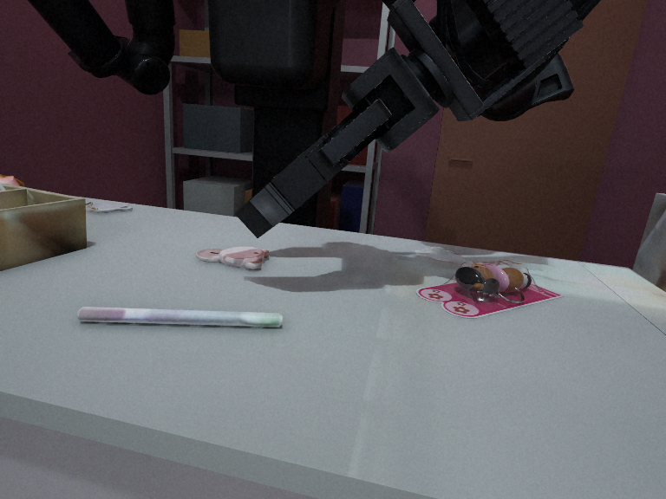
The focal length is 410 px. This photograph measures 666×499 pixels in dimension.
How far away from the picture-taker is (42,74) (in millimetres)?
1397

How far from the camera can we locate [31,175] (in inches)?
55.48

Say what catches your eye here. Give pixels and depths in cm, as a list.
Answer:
- pastel pen [238, 320]: 26.3 cm
- pink keychain card [477, 293]: 33.0 cm

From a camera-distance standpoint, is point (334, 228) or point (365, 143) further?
point (334, 228)

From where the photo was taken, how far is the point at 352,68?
1.761 m

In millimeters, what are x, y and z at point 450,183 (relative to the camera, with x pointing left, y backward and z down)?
(-623, -2177, -352)

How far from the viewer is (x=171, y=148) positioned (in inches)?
79.71

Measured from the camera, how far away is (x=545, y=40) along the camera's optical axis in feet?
0.932

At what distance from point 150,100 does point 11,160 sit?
77.5 cm

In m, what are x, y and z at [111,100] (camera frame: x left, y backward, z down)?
(0.927, -1.719, -0.623)

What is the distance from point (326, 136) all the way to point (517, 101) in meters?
0.331

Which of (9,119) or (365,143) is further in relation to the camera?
(9,119)

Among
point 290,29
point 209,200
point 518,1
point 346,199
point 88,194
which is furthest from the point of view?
point 209,200

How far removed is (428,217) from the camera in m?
2.248

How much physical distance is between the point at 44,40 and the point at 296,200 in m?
1.602

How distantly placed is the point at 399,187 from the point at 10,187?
2.003 meters

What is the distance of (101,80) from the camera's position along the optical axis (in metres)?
1.654

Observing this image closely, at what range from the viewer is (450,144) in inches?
83.71
